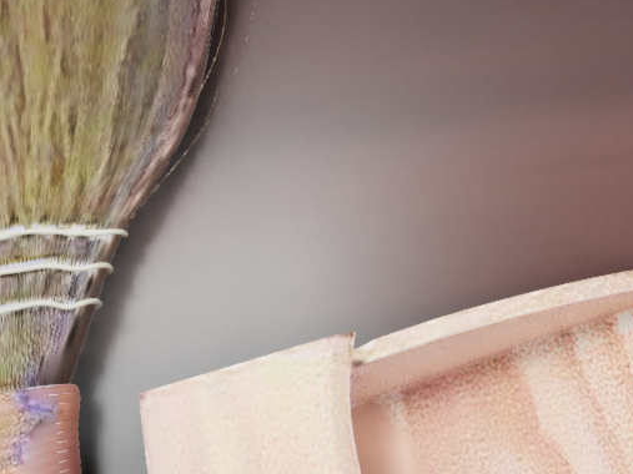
<question>Of the spot at pixel (211, 406) and the spot at pixel (480, 413), which lies nearer to the camera?
A: the spot at pixel (211, 406)
B: the spot at pixel (480, 413)</question>
<answer>A: the spot at pixel (211, 406)</answer>
<question>Which one is less deep in the scene, the spot at pixel (50, 387) or the spot at pixel (250, 109)?
A: the spot at pixel (50, 387)
B: the spot at pixel (250, 109)</question>
<answer>A: the spot at pixel (50, 387)</answer>
<question>How far is the broom seen at (28, 34) from me, looking through this camera?
A: 21.7 centimetres
B: 34.2 centimetres</question>
<answer>B: 34.2 centimetres</answer>
<question>Give the depth of the spot at pixel (277, 299) relative to the camera.
A: 34.1 centimetres
B: 3.7 centimetres
C: 16.2 centimetres
D: 7.7 centimetres</question>
<answer>A: 34.1 centimetres</answer>
<question>What's the depth to the spot at pixel (50, 119)?
A: 33.5 centimetres
B: 67.4 centimetres
C: 16.7 centimetres</question>
<answer>A: 33.5 centimetres</answer>
<question>What's the depth of the spot at pixel (572, 170) in this frame?
A: 64.0 centimetres
B: 35.0 centimetres</question>
<answer>B: 35.0 centimetres</answer>
